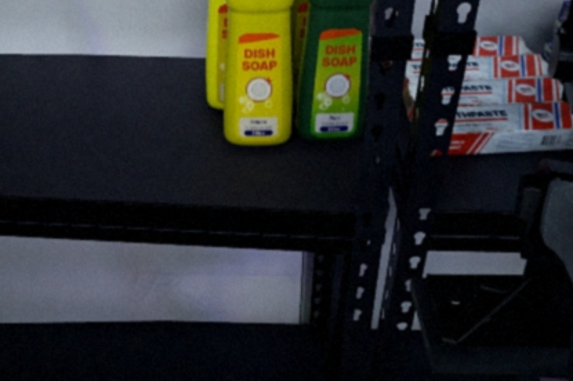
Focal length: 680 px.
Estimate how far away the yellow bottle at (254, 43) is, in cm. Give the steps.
Real span ~ 7.4 cm
Endpoints: (226, 43), (291, 44)
Span in pixels = sqrt((291 - 226)**2 + (44 - 43)**2) = 65 px
Distance from the camera = focal length * real span / span in pixels = 680 * 7.4 / 65 = 77.4 cm
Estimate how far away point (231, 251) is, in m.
1.272
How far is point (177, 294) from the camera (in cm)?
133.8
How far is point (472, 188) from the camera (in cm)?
77.1
